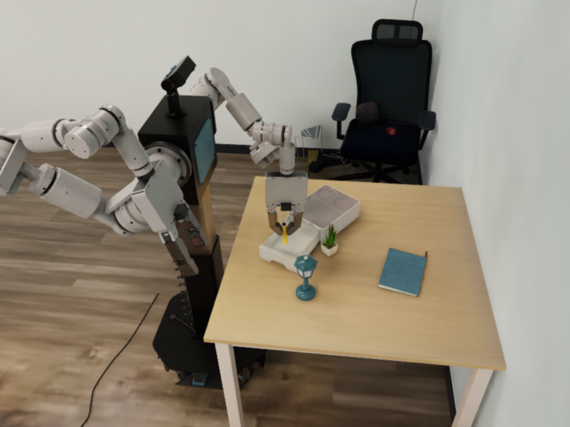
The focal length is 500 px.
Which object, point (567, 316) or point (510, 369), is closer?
point (567, 316)

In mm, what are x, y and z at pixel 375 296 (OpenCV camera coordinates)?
(340, 311, 1856)

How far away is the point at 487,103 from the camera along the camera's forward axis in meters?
2.022

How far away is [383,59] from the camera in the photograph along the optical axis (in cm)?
330.0

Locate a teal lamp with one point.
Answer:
[302,291]

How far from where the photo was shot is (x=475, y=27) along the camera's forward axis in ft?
7.561

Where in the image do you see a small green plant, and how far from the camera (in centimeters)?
[331, 247], 200.9 centimeters

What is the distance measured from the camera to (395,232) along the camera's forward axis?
7.017 ft

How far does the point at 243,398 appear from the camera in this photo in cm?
237.2

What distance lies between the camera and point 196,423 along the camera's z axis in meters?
2.278

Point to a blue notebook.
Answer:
(407, 279)

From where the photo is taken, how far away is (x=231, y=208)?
139.36 inches

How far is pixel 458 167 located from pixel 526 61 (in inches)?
36.63

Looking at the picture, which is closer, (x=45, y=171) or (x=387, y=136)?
(x=45, y=171)

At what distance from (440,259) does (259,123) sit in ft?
3.017

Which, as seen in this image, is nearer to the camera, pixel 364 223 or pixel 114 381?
pixel 364 223

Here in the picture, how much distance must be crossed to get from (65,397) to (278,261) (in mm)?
1318

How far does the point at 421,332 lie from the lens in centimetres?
172.1

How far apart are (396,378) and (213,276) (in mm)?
1069

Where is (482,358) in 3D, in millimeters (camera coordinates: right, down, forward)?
(651, 479, 1632)
